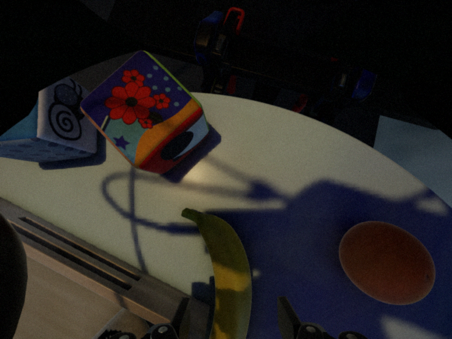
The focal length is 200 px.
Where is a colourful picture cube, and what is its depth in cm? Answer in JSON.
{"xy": [145, 137], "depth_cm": 16.3}
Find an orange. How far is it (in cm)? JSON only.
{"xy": [405, 267], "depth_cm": 16.0}
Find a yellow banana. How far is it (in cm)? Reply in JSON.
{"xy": [226, 274], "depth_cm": 19.3}
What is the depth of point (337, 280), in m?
0.226
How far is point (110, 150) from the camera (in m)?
0.246
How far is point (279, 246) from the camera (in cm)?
23.1
